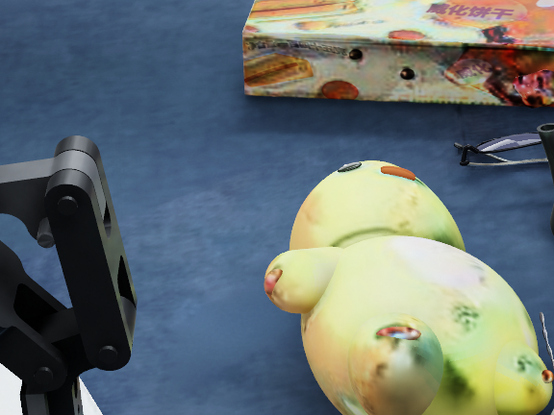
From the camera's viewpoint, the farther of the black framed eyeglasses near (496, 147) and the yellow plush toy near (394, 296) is the black framed eyeglasses.
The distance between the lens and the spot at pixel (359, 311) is 90.9 cm.
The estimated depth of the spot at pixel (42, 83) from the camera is 131.2 cm.
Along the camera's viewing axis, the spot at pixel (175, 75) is 131.0 cm out.
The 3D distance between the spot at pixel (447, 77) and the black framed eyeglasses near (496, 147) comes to 8.9 cm.
